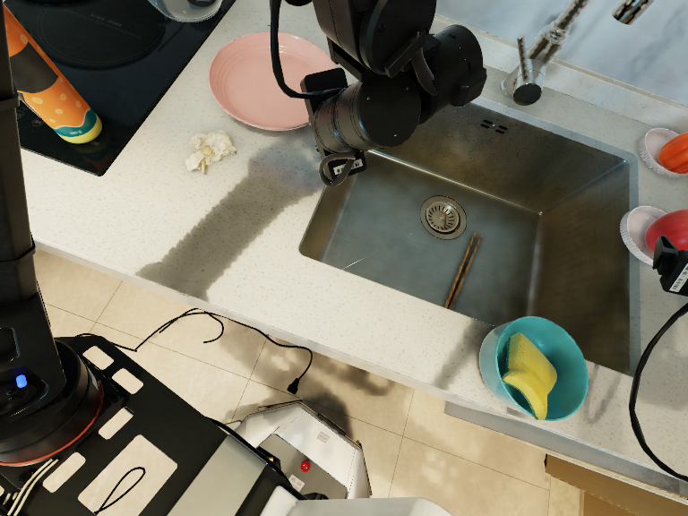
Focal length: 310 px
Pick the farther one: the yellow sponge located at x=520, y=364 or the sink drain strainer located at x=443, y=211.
the sink drain strainer
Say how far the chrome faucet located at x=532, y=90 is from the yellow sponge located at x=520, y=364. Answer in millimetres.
417 mm
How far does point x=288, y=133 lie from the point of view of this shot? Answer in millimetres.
473 mm
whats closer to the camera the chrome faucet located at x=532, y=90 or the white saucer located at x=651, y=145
the chrome faucet
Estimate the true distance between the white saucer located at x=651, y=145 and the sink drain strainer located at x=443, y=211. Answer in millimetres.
379 mm
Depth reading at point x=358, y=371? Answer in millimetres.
1166 mm
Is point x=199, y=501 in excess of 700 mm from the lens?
no
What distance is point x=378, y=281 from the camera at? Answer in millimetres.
637 mm
